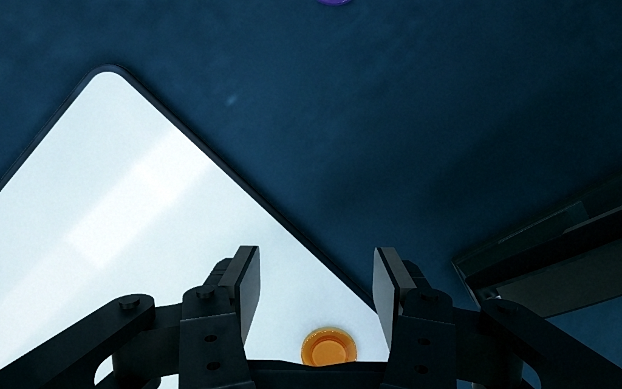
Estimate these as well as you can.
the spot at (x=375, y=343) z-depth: 22.1 cm.
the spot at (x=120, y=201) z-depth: 20.5 cm.
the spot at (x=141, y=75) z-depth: 19.7 cm.
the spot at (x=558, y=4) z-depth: 18.6 cm.
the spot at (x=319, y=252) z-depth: 20.9 cm.
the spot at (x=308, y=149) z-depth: 20.3 cm.
